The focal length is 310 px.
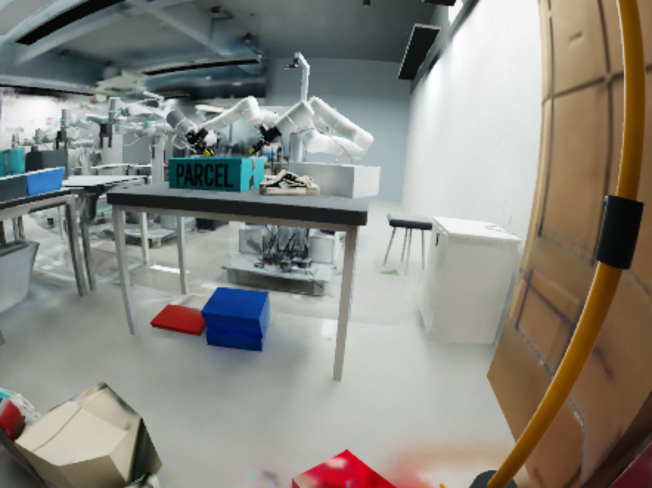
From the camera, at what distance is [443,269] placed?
60.51 inches

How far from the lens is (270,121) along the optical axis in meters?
2.185

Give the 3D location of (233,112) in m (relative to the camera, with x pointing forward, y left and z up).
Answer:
(1.943, 0.630, 0.886)

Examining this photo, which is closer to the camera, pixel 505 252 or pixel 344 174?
pixel 344 174

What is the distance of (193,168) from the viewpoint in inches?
53.33

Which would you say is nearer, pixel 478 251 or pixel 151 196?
pixel 151 196

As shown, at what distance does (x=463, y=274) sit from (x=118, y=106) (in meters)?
2.679

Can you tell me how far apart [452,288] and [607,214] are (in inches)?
53.49

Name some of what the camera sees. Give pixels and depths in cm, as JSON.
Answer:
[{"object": "teal shoebox", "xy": [242, 177], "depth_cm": 134.6}, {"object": "blue box", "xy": [241, 330], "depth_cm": 148.3}]

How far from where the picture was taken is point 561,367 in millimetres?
327

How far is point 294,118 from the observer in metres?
1.459

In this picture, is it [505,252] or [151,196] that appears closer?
[151,196]

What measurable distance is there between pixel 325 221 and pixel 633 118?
37.52 inches

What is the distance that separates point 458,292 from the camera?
5.101 ft

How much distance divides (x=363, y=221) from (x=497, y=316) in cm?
107.8

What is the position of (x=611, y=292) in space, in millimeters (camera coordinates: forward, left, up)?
(266, -344, -62)

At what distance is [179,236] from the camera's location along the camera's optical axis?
187.5 cm

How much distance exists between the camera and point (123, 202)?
1.212 m
